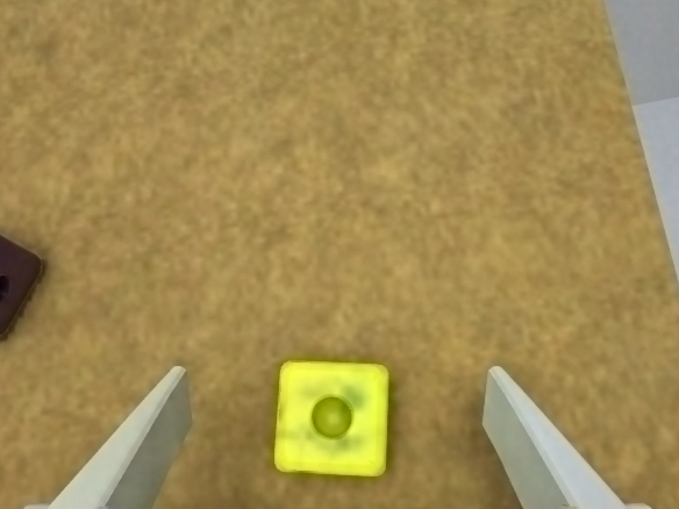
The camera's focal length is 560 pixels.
Q1. In the wrist camera's image, what's the vertical gap between point [135, 65] and the gripper's pointing direction?
A1. 8.7 cm up.

Q2. If the gripper were to line up with point [135, 65], would it shift left or right?
A2. Left.

Q3. In this picture, how far from the camera is point [615, 425]?
A3. 19.6 cm.

Q4. left/right + up/down from the gripper axis to point [243, 48]
A4. 3.9 cm left, 9.4 cm up.

Q5. Looking down from my wrist, is point [615, 425] off to my left?
A5. No.

Q6. How far past the fingertips, in the pointing direction, is point [135, 65]?
A6. 11.7 cm.

